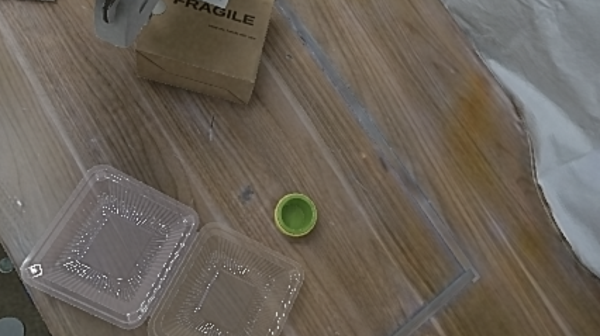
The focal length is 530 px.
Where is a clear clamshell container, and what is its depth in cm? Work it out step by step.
Location: (138, 242)
Opposite edges: (55, 218), (283, 325)
Size in the image = √((283 - 55)² + (325 - 218)²) = 252 px
Real size ≈ 28.9 cm
Depth = focal length · real size / size in the image = 530 · 28.9 / 252 = 60.8 cm
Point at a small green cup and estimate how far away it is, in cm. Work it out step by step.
Location: (300, 215)
Opposite edges: (296, 194), (296, 234)
Size in the image = 234 - 194 = 40 px
Real size ≈ 5.2 cm
Depth = focal length · real size / size in the image = 530 · 5.2 / 40 = 68.9 cm
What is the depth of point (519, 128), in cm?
89.0
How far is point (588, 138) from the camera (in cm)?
81.8
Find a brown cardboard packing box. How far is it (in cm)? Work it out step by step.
Location: (214, 20)
Opposite edges: (159, 15), (263, 42)
Size in the image = √((263 - 159)² + (42 - 15)²) = 107 px
Real size ≈ 13.3 cm
Depth = focal length · real size / size in the image = 530 · 13.3 / 107 = 65.9 cm
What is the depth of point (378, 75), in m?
0.837
